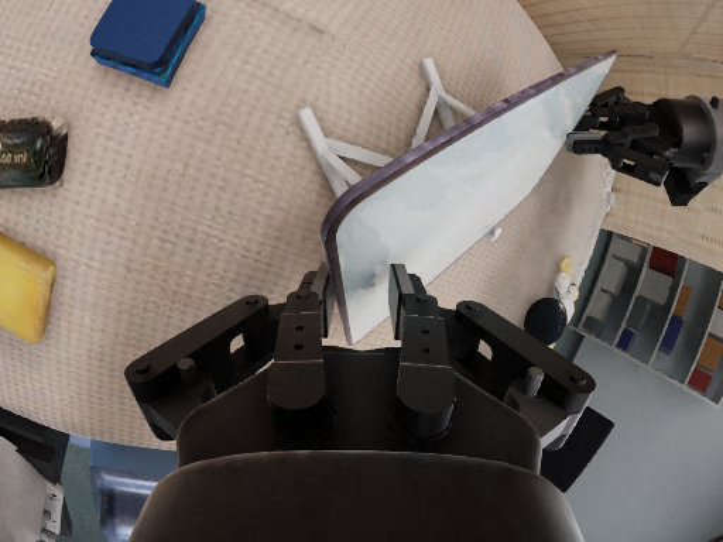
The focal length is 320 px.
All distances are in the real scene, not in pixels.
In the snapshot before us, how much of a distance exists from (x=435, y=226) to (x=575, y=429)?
62.72 inches

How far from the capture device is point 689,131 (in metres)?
0.162

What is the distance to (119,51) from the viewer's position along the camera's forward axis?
0.399 ft

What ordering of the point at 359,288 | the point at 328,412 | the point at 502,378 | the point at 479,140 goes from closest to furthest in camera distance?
the point at 328,412 → the point at 502,378 → the point at 479,140 → the point at 359,288

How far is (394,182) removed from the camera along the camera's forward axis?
0.307 feet

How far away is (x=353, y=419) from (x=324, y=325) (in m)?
0.067

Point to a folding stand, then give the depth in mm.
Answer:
(312, 131), 233 mm

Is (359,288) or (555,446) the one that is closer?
(555,446)

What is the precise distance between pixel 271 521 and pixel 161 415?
6.4cm

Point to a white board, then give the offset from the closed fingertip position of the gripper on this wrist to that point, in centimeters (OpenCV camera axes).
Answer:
(427, 189), offset (2.5, -3.8, -3.9)

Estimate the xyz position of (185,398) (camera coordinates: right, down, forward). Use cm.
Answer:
(-4.7, 3.4, 7.1)

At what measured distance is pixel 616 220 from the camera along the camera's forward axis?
58.4cm

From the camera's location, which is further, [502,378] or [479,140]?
[479,140]

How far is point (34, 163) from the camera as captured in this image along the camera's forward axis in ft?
0.394

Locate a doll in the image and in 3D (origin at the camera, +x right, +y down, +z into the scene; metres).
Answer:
(548, 319), at (0.311, 0.081, 0.458)

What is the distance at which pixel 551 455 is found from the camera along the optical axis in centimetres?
118.4

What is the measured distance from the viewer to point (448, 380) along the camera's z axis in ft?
0.206

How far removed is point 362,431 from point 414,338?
0.101 ft

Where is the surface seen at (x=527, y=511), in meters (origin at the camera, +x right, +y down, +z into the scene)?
(0.017, 0.024, 0.022)

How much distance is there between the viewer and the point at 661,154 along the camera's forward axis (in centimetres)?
18.9

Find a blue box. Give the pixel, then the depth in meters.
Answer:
(139, 37), 0.125 meters
